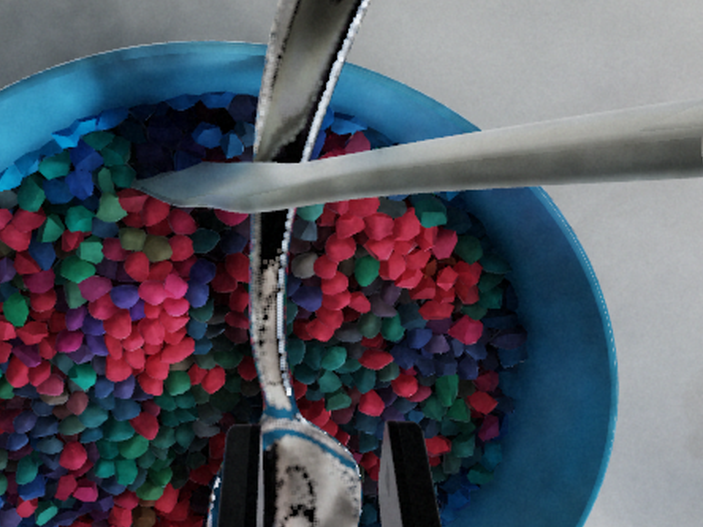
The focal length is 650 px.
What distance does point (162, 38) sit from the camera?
0.17m

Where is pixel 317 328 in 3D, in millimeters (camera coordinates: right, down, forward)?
(-9, 16, 163)

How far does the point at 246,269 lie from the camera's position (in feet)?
0.51

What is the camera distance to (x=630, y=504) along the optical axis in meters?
0.26

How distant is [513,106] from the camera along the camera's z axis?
189 millimetres

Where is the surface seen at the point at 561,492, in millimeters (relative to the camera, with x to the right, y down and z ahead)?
(49, 54, 166)

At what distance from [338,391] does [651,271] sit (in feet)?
0.37

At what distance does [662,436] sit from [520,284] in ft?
0.40

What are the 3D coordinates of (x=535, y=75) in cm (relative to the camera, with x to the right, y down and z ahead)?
(5.2, -5.4, 18.6)

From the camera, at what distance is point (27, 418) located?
0.536 feet

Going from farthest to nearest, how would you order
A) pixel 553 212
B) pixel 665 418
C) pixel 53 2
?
pixel 665 418 > pixel 53 2 > pixel 553 212

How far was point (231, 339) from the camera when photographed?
16.5cm

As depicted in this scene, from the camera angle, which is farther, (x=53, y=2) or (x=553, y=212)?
(x=53, y=2)

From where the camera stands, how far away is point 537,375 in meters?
0.17

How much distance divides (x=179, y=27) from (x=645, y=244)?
0.16 metres

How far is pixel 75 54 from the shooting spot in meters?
0.17

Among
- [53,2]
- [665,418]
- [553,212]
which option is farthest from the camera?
[665,418]

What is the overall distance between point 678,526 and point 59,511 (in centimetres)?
21.9

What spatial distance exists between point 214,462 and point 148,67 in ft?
0.37

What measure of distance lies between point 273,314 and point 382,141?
4.5 centimetres

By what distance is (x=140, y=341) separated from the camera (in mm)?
157
